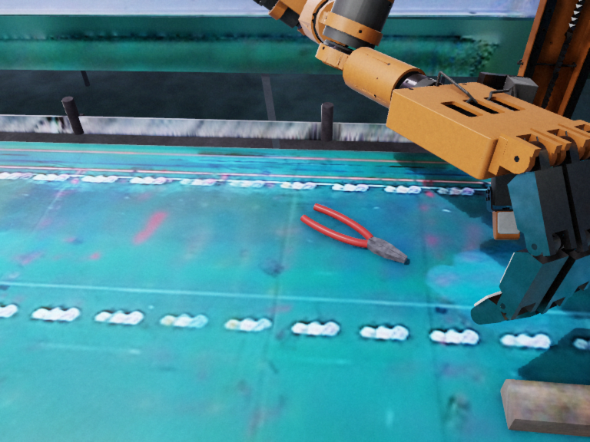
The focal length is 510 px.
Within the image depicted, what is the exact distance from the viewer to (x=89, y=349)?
1.838ft

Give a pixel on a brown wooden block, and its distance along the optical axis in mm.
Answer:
(523,404), 478 mm

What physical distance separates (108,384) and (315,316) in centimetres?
23.2

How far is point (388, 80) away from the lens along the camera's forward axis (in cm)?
53.1

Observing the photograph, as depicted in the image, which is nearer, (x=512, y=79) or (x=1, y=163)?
(x=512, y=79)

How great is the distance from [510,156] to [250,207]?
0.41m

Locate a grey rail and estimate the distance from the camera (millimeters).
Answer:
(149,123), 890 millimeters

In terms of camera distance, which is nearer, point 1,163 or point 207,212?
point 207,212

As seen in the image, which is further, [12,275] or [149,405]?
[12,275]

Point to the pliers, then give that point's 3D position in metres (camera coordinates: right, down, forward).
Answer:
(378, 249), at (0.105, 0.035, 0.645)

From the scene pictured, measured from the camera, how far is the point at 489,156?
1.313 ft

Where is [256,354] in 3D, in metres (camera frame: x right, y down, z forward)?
(-0.041, 0.144, 0.552)

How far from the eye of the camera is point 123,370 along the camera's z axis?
54.1 centimetres

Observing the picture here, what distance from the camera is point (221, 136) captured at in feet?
2.94

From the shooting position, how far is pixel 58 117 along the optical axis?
2.939ft

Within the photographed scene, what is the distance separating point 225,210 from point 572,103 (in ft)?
3.02

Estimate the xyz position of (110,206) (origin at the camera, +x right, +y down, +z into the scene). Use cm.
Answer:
(-26.5, -2.0, 73.3)

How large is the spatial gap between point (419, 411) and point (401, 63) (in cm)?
35.6

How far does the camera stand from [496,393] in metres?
0.51

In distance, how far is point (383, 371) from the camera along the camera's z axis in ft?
1.75
